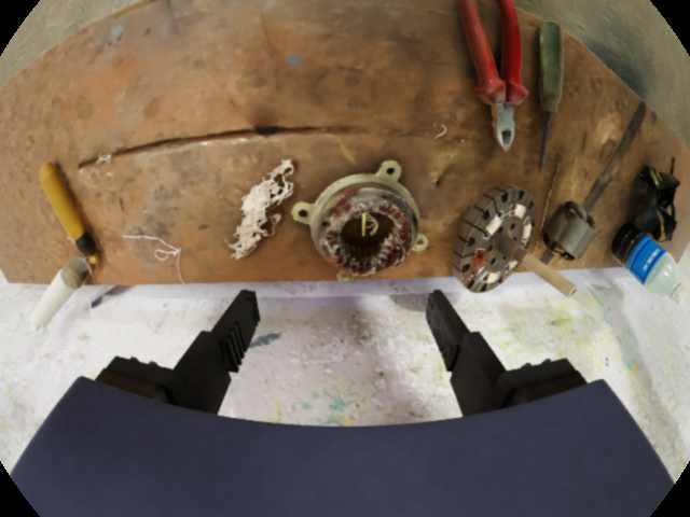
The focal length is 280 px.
Operator: Relative to the camera, is the long dark metal strip at 629,137 farther off than the screwdriver at 554,40? Return a boolean.
Robot: True
Operator: I'm checking: the red handled pliers at 501,101 further than 32 cm from the camera? Return a boolean.
Robot: False
Operator: I'd like to know the distance between the long dark metal strip at 629,137 and the grey motor stator at 507,249. [centimetres] Round it. Leave out the unit.
Robot: 30
Operator: So how far away from us is the large stator at 374,259 in this picture? [centimetres] Round it. Leave out the unit.
Robot: 27
Operator: What is the distance between the camera and the plastic bottle at 652,263? [centimetres] Round it. Leave out the unit.
Robot: 24
Operator: Give me the range from the camera to the grey motor stator at 507,249. [centimetres] Round it. Leave out the unit.
Robot: 26
